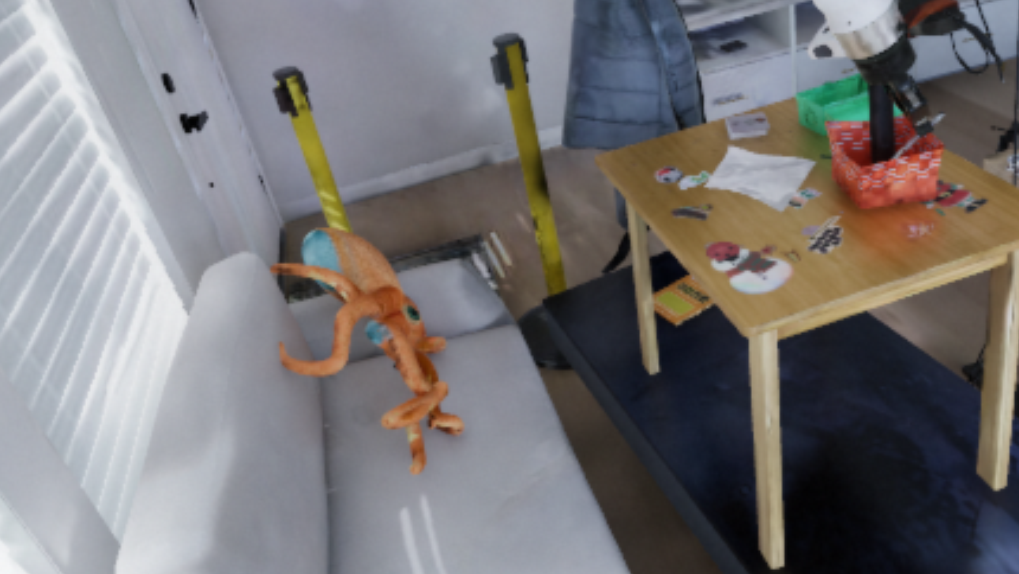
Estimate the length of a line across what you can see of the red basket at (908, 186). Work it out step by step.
True size: about 15.3 cm
Edges: (832, 164), (937, 164)
Apparent size = 937 - 832 = 105 px
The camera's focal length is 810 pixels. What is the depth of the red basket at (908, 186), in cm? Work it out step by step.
Distance = focal length * true size / apparent size = 810 * 15.3 / 105 = 118.0 cm
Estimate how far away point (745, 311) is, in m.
1.104
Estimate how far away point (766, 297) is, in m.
1.121
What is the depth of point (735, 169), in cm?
143.3
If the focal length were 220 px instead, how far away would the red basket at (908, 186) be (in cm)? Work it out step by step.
Distance = focal length * true size / apparent size = 220 * 15.3 / 105 = 32.1 cm
